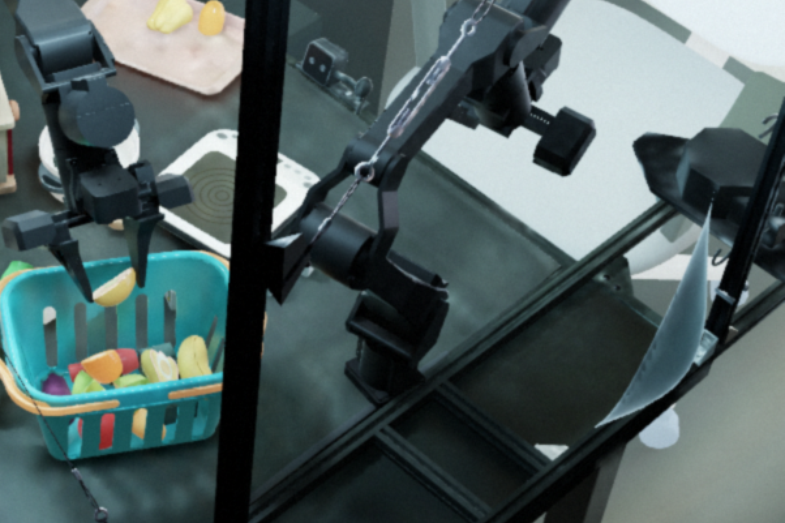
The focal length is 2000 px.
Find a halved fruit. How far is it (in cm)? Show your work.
Position in the image: (111, 295)
Edge pixels: (96, 303), (135, 278)
Size in pixels = sqrt((135 - 96)^2 + (303 - 278)^2) = 46 px
Actual size ≈ 4.9 cm
Distance = focal length * actual size / size in pixels = 2000 * 4.9 / 46 = 213.0 cm
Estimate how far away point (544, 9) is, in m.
1.928
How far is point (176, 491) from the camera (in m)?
2.037
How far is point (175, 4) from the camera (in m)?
2.498
